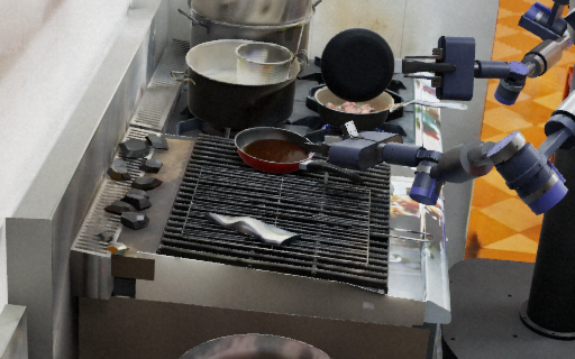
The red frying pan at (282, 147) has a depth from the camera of 304 centimeters.
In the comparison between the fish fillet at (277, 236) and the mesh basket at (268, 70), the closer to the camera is the fish fillet.
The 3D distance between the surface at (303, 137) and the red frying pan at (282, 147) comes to 6 centimeters.
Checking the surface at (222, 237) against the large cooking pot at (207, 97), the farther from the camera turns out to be the large cooking pot at (207, 97).
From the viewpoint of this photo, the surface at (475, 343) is 322 centimeters away.
